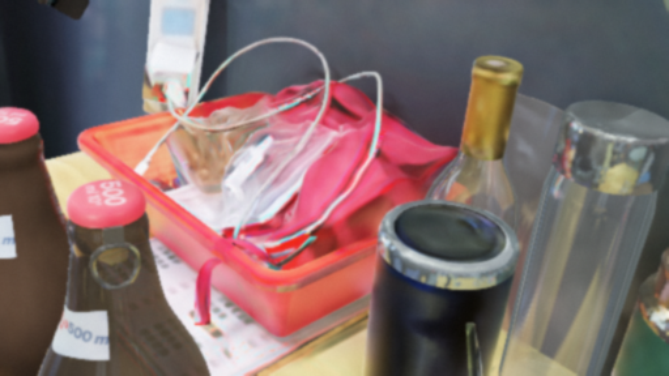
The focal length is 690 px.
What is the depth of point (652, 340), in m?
0.400
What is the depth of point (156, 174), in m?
0.685
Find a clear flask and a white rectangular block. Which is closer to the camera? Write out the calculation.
Clear flask: pixel (591, 260), depth ≈ 41.5 cm
White rectangular block: pixel (160, 62), depth ≈ 65.8 cm
Depths: 41.5 < 65.8
Closer to the camera: clear flask
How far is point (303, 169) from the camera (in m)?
0.548
